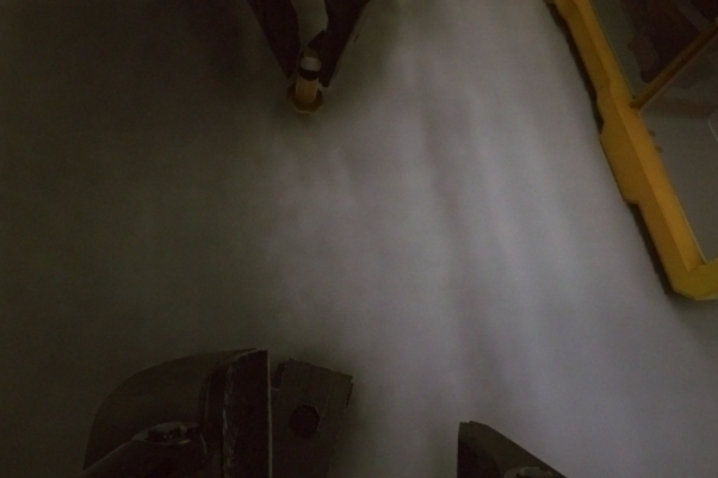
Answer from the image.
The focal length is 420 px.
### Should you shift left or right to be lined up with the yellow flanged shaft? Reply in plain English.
For alignment with the yellow flanged shaft, the direction of travel is left.

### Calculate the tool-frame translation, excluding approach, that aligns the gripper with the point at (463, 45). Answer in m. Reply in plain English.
To line the gripper up with the point at (463, 45) in its own frame, it should move 0.061 meters to the right and 0.204 meters up.

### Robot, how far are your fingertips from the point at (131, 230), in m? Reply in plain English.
The distance from the fingertips to the point at (131, 230) is 0.145 meters.

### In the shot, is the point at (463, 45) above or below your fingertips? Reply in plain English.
The point at (463, 45) appears above the fingertips in the shot.

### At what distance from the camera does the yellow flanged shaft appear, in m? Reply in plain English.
In camera coordinates, the yellow flanged shaft has a depth of 0.207 meters.

